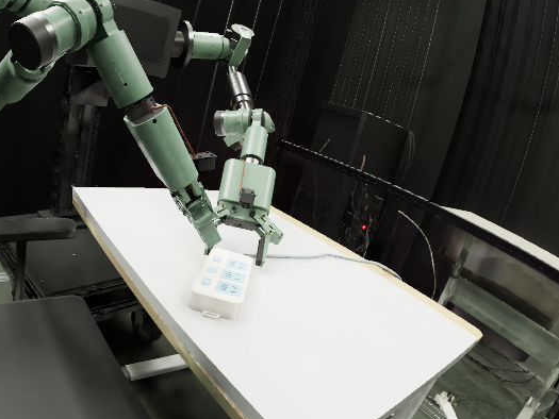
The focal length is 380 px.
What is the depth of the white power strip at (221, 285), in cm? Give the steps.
Physical size ≈ 6.9 cm
Edge pixels: (195, 279), (245, 291)
Size in pixels = √((245 − 195)² + (291 − 279)²) = 51 px
Depth = focal length × physical size ÷ size in pixels = 380 × 6.9 ÷ 51 = 51.4 cm
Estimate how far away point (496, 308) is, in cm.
163.2
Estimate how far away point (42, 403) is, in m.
0.500
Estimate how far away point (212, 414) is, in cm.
114.2
